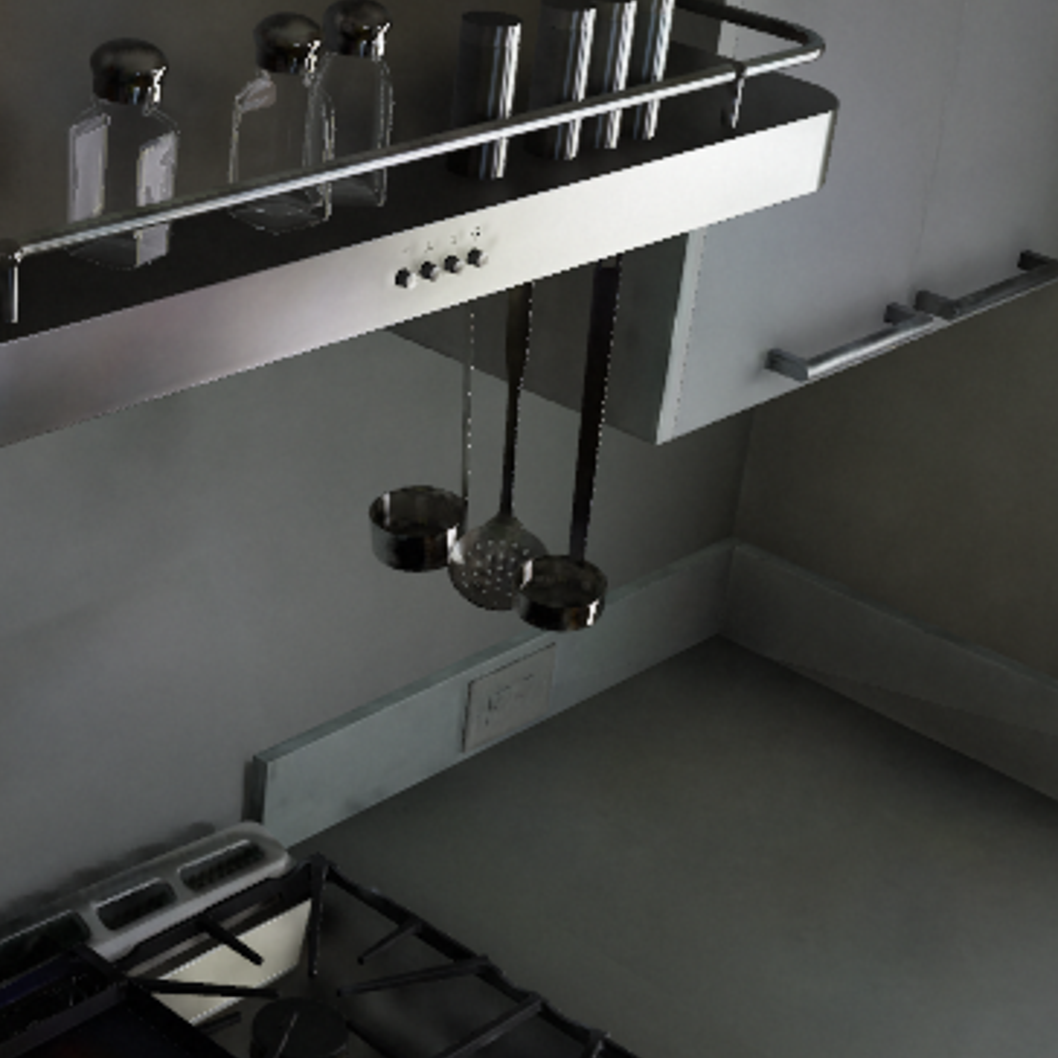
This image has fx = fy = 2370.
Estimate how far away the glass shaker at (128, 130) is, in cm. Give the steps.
True size: about 5.1 cm
Endpoints: (67, 130), (179, 130)
Size in the image = 179 - 67 = 112 px
Distance = focal length * true size / size in the image = 2370 * 5.1 / 112 = 107.9 cm
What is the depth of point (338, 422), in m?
1.952
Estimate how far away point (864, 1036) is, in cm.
192.6
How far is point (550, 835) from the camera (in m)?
2.151
